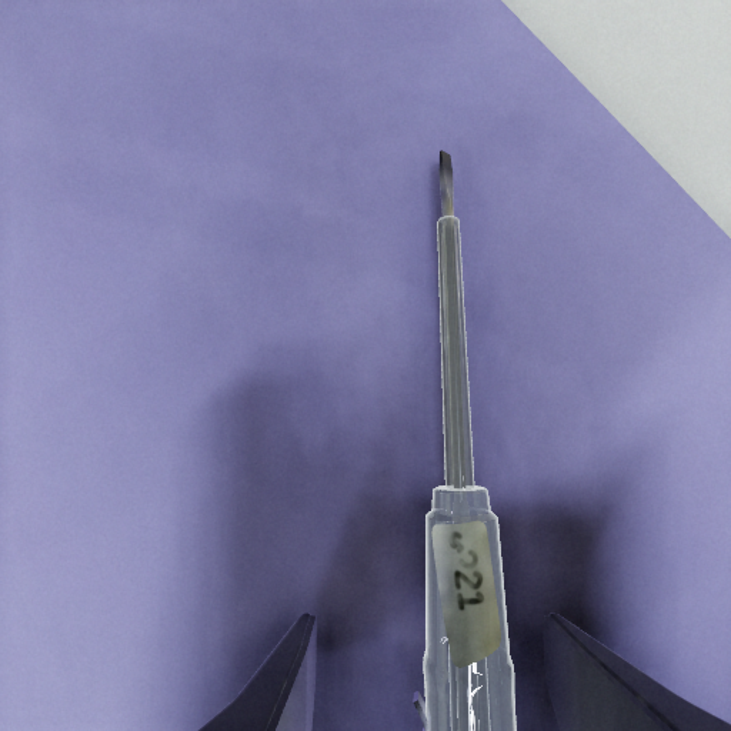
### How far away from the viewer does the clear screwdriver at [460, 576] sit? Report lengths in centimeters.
Depth: 7.6 centimeters.

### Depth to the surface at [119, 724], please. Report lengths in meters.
It's about 0.085 meters away.

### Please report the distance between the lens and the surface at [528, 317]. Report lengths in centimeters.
I'd say 9.5 centimeters.

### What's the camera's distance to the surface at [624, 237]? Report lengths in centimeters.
That's 9.7 centimeters.

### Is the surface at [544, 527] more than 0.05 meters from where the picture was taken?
Yes

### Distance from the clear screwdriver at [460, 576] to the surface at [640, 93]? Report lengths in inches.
Approximately 4.3 inches.

